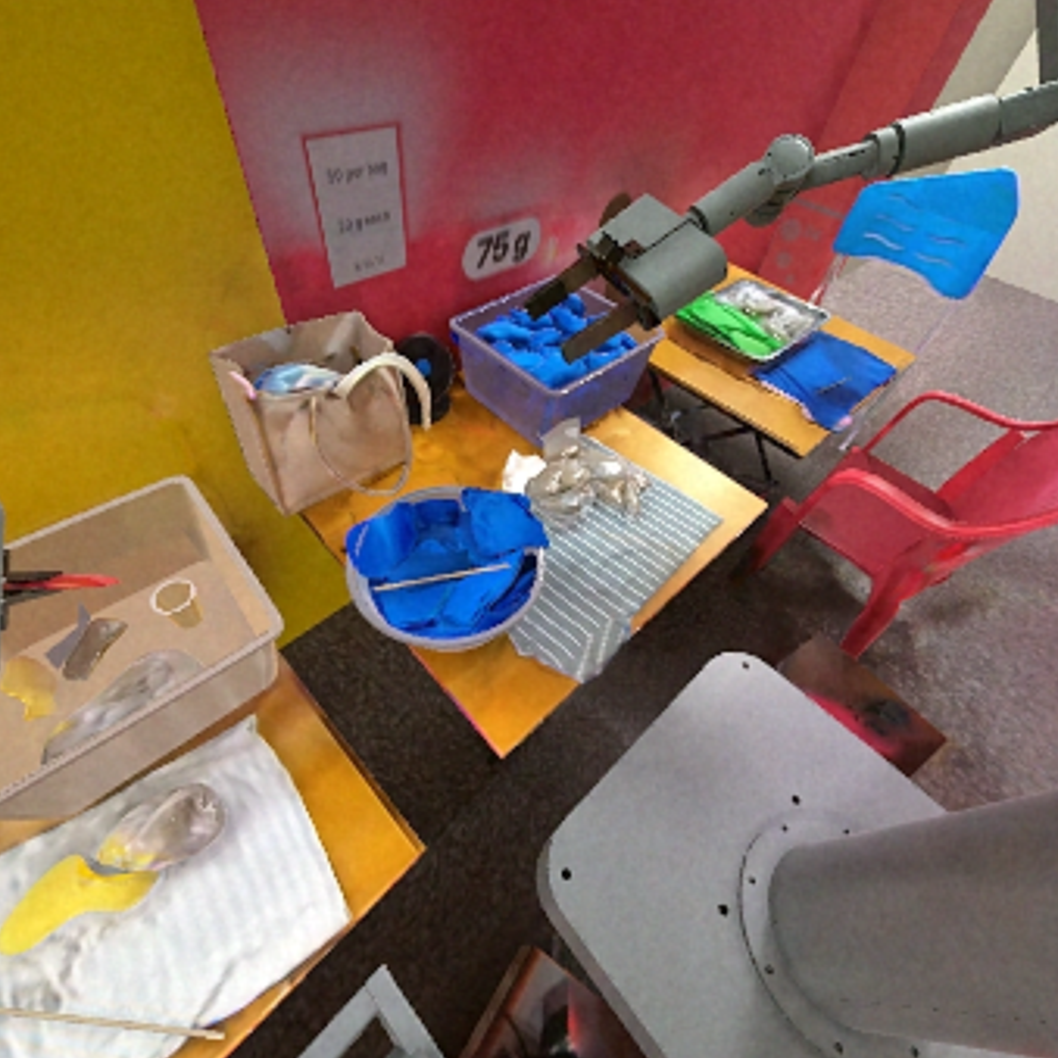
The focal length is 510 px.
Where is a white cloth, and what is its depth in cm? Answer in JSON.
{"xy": [166, 947], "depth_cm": 48.9}
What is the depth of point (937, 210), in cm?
135.7
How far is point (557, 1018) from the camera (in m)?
0.70
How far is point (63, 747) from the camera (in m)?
0.57
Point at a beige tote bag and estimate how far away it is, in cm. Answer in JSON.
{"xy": [332, 426], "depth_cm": 67.9}
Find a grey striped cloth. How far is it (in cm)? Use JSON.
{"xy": [566, 622], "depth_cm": 68.6}
